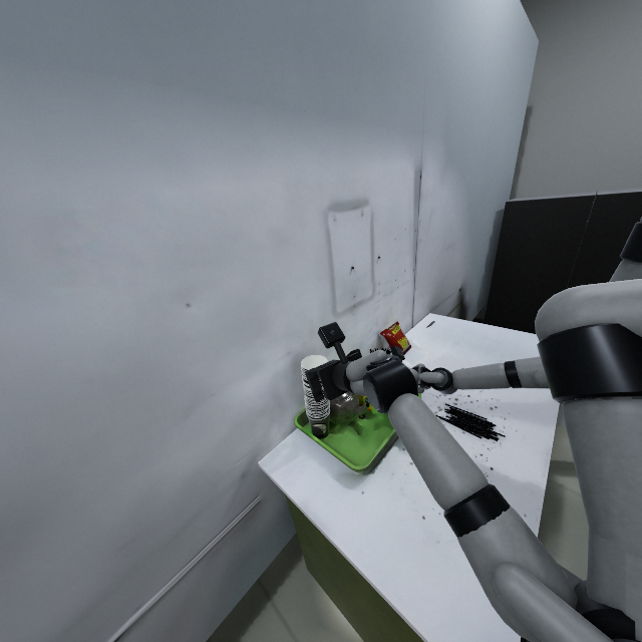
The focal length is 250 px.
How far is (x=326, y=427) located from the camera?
759 millimetres

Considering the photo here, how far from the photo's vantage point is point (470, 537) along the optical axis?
0.792 ft

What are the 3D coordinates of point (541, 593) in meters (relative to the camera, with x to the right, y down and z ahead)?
(0.171, 0.211, 0.196)

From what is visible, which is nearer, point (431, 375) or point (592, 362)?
point (592, 362)

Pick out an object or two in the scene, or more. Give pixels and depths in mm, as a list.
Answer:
- red snack bag [399,338]: 1109 mm

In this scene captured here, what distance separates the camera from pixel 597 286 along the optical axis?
23.9 cm

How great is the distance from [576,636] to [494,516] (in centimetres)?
7.4

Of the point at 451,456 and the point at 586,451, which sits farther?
the point at 451,456

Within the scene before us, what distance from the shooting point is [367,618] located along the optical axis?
2.401 feet

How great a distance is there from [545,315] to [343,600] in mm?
1113

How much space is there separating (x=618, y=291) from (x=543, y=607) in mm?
261

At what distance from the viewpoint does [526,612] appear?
0.19 metres

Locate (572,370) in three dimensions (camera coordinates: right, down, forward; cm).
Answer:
(22.7, 4.5, 22.8)

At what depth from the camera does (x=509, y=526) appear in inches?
9.19

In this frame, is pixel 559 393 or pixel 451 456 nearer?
pixel 559 393

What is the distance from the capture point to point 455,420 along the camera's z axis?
772 millimetres

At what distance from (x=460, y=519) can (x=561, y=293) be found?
0.25 m

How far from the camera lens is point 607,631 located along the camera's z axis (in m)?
0.18
